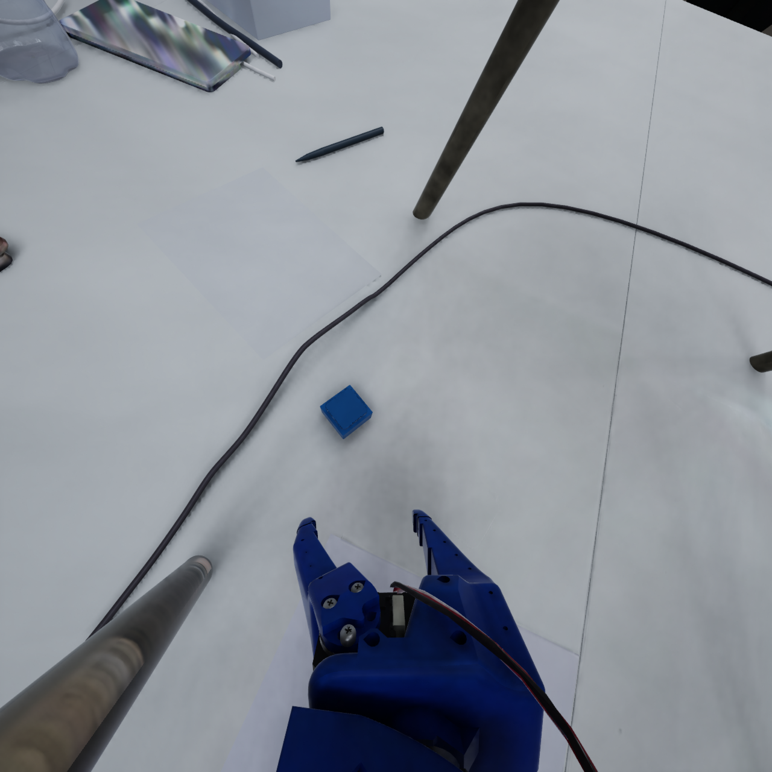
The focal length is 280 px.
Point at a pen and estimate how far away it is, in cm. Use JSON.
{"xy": [341, 143], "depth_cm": 36.4}
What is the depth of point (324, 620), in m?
0.085
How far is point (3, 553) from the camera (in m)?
0.189
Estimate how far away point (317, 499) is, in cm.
22.5
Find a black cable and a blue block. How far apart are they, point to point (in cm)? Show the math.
Black cable: at (310, 340), depth: about 23.5 cm
Blue block: at (350, 417), depth: about 22.7 cm
Gap across the image: about 7.3 cm
Depth gap = 23.5 - 22.7 = 0.8 cm
Distance = sqrt(gap across the image^2 + depth gap^2) = sqrt(7.3^2 + 0.8^2) = 7.3 cm
